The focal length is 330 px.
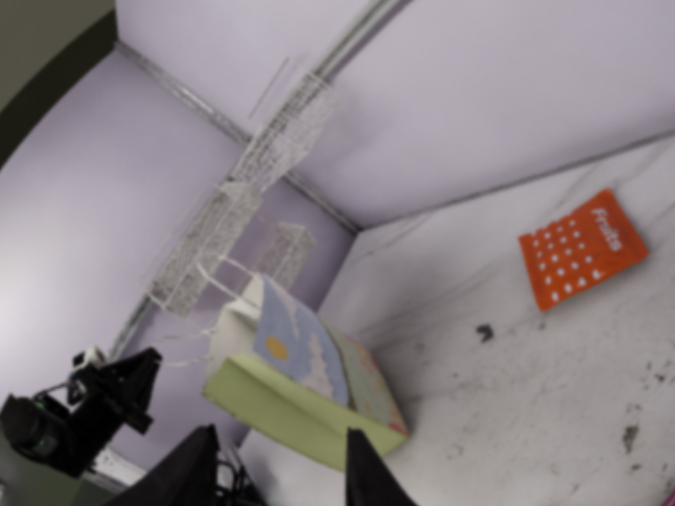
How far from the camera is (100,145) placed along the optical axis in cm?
65.2

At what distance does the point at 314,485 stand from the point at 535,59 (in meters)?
0.729

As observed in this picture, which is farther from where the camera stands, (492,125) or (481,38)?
(492,125)

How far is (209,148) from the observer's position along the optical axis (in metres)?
0.807

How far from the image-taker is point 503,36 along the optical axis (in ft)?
1.086

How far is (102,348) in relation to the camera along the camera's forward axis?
0.633m

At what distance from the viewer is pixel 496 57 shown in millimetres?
364

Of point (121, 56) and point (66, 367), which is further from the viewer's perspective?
point (121, 56)

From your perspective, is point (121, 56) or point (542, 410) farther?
point (121, 56)

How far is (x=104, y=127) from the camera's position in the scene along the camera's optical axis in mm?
657

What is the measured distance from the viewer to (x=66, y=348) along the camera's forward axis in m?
0.583

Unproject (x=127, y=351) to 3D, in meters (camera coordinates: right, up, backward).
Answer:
(-0.501, -0.254, -0.666)

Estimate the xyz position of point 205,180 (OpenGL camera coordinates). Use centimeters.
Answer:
(-34.3, 18.5, -79.7)

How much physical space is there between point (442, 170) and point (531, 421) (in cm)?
47.4

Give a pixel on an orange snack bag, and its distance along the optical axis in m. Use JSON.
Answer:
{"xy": [558, 262], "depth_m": 0.348}

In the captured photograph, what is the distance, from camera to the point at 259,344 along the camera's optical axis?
1.056 ft

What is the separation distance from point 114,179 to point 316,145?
51.2cm

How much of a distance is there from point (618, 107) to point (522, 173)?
23.0cm
